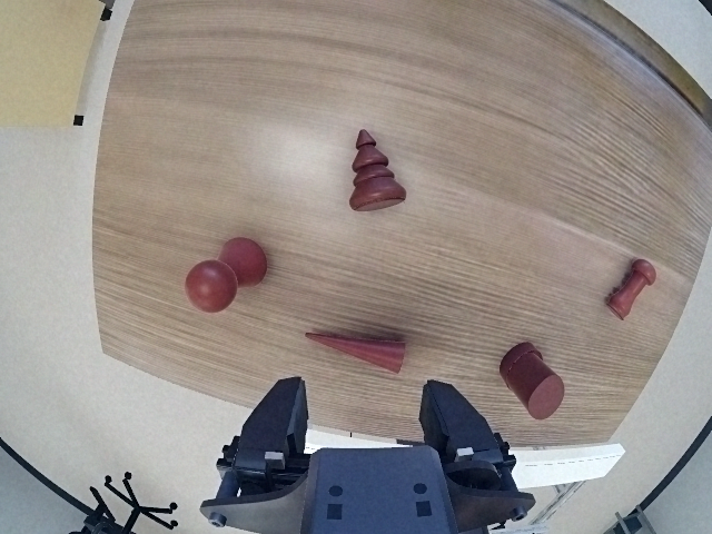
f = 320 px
Looking at this photo, what's the depth of the dark red toy seen at [375, 171]? Reply in plain English.
Answer: The dark red toy seen at [375, 171] appears at a camera distance of 180 mm.
Looking at this photo, what's the depth of the red disc seen at [516, 353]? Reply in plain English.
Answer: The red disc seen at [516, 353] appears at a camera distance of 234 mm.
Looking at this photo, what's the depth of the surface at [190, 326]? Reply in plain English.
Answer: The surface at [190, 326] appears at a camera distance of 243 mm.
Looking at this photo, what's the depth of the red cylinder seen at [532, 377]? Reply in plain English.
Answer: The red cylinder seen at [532, 377] appears at a camera distance of 201 mm.
Looking at this photo, what's the depth of the red knobbed rod seen at [617, 299]? Reply in plain English.
Answer: The red knobbed rod seen at [617, 299] appears at a camera distance of 212 mm.
